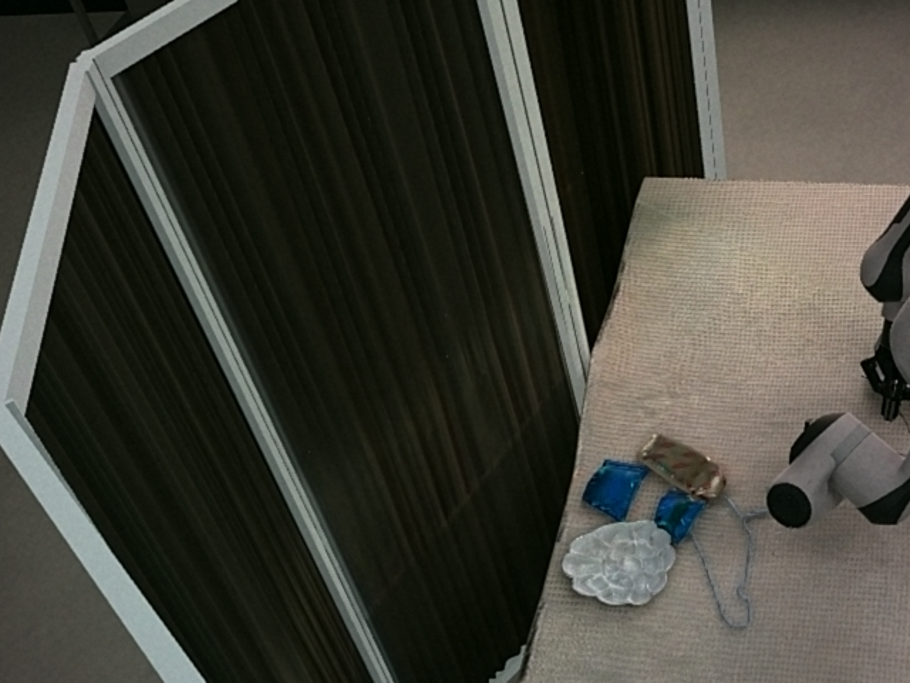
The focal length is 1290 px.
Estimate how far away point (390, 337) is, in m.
2.04
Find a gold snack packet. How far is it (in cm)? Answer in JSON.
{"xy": [700, 480], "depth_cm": 214.4}
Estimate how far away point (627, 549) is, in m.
2.11
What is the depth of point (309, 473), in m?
2.03
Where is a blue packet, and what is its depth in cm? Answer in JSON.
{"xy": [614, 477], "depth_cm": 219.9}
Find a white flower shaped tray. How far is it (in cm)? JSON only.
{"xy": [636, 548], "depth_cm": 210.4}
